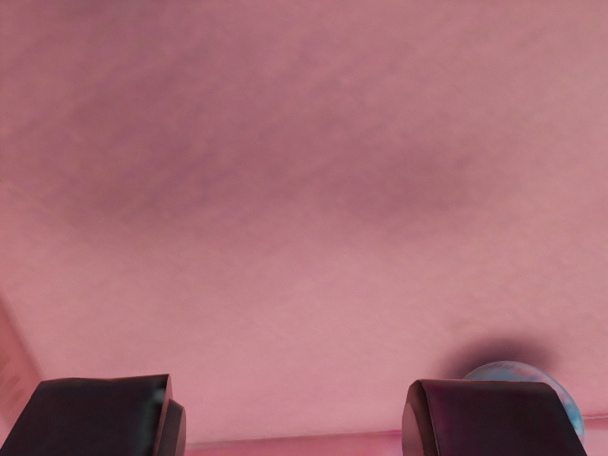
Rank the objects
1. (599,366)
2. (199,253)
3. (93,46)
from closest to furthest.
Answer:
(93,46) < (199,253) < (599,366)

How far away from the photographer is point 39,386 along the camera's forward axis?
134mm

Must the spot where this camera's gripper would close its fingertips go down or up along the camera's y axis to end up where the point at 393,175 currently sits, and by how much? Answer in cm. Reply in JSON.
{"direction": "up", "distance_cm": 4.9}

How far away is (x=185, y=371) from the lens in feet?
0.733

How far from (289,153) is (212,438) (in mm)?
129

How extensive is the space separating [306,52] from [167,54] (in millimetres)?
30

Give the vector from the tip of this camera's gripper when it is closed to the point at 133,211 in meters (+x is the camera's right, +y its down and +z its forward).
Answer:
(-0.042, -0.040, 0.029)

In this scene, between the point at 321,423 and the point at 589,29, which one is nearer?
the point at 589,29

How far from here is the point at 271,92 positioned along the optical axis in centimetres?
15.6

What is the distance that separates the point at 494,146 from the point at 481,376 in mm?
81

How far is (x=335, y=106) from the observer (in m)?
0.160

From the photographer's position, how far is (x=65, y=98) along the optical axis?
0.154 metres

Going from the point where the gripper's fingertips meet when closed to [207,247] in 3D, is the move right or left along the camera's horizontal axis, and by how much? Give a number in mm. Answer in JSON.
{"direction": "left", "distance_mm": 24}

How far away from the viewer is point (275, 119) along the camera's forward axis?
0.528 ft

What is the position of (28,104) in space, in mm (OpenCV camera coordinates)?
(-61, -27, 154)

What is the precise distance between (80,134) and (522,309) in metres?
0.138

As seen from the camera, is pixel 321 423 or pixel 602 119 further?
pixel 321 423

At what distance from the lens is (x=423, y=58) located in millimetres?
153

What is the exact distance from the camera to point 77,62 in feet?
0.485

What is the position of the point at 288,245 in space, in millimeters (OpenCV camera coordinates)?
(-4, 5, 188)

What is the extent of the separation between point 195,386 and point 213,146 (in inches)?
3.83

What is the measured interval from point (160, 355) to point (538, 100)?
0.133 m

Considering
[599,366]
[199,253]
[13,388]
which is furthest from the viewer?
[599,366]

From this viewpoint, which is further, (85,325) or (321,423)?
(321,423)

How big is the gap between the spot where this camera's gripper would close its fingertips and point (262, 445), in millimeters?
115

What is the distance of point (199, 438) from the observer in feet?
0.823

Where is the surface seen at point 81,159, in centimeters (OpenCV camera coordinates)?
(-5.3, -1.6, 16.5)
